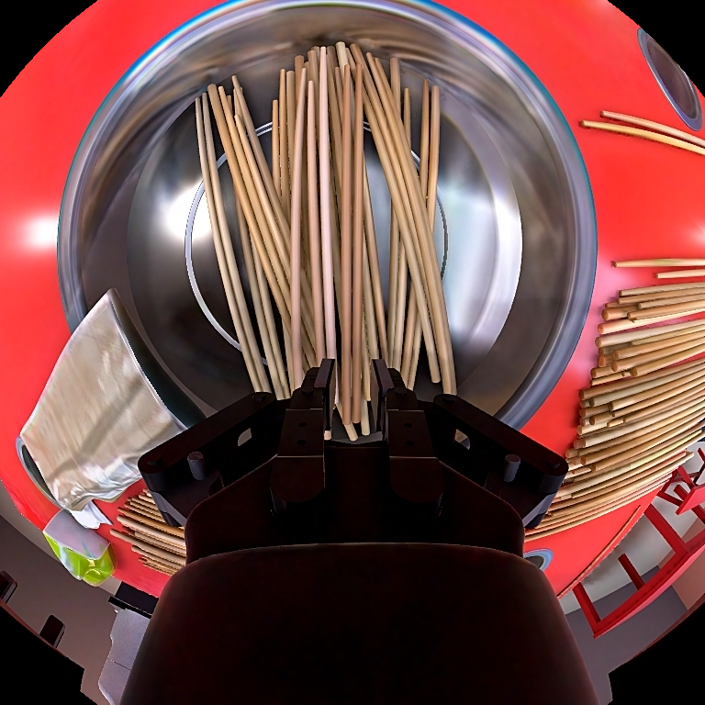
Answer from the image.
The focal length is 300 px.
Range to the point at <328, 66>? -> approximately 14.1 cm
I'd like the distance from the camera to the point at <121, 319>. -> approximately 13.7 cm
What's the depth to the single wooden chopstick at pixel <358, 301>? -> approximately 19.3 cm
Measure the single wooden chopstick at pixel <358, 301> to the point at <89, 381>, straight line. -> approximately 19.6 cm
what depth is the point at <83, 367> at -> approximately 14.6 cm
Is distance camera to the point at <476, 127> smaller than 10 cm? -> nope
